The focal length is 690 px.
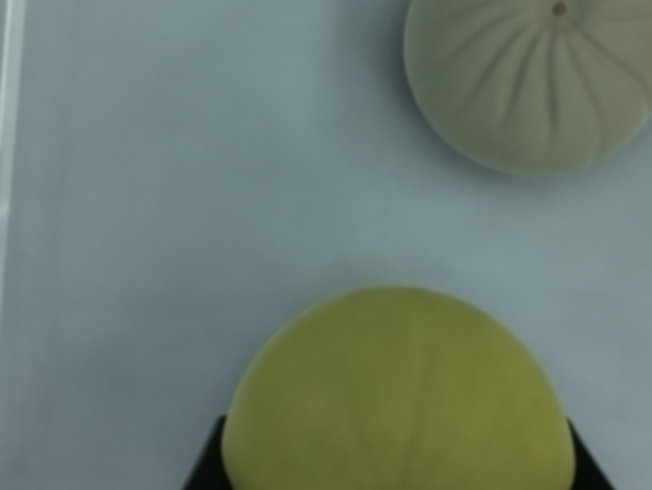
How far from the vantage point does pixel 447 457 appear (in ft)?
0.293

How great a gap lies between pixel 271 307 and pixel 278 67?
0.181ft

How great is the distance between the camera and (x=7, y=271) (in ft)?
0.519

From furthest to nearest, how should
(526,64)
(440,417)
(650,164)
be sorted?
(650,164)
(526,64)
(440,417)

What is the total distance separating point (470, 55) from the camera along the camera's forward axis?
0.123 meters

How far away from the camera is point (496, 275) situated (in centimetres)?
15.9

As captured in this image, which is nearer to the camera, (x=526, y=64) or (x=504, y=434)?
(x=504, y=434)

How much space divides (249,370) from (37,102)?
0.089 meters

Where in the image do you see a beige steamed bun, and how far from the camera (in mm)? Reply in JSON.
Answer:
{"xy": [511, 56], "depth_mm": 120}

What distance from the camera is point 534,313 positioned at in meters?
0.160

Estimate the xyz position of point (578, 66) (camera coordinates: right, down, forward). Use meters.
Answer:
(0.044, -0.032, 0.119)

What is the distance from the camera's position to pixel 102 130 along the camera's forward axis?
0.524ft

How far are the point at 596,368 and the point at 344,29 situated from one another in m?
0.097

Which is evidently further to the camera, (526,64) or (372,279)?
(372,279)

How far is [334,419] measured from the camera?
9.2 centimetres

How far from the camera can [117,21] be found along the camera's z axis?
0.521 ft

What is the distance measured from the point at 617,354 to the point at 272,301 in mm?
80

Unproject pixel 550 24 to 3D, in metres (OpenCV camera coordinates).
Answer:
(0.040, -0.039, 0.120)
